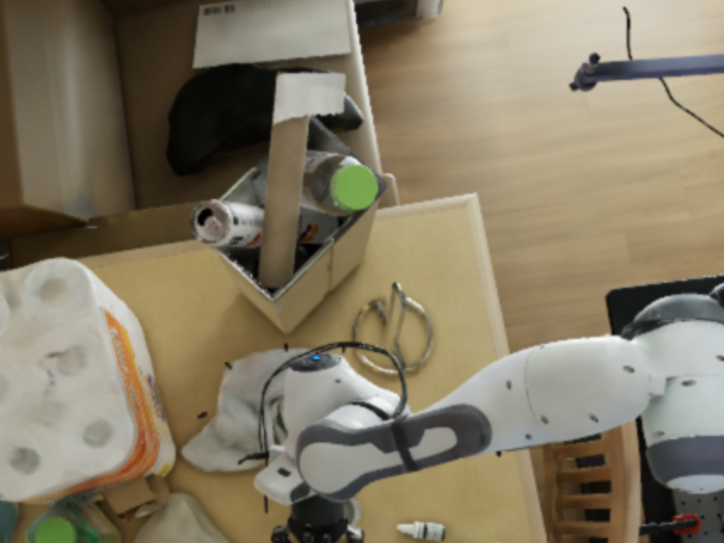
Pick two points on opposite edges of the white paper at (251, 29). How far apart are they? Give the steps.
Actual span ≈ 31.7 cm
Edge pixels: (196, 35), (347, 20)
Span in the image = √((347 − 196)² + (35 − 20)²) = 152 px
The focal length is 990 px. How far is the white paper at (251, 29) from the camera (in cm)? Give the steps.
Depth = focal length × actual span ÷ span in the image = 990 × 31.7 ÷ 152 = 206.5 cm
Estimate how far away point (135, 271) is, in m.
1.667
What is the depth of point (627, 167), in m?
2.502
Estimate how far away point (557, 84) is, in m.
2.551
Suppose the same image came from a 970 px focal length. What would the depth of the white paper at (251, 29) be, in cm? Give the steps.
Depth = focal length × actual span ÷ span in the image = 970 × 31.7 ÷ 152 = 202.3 cm
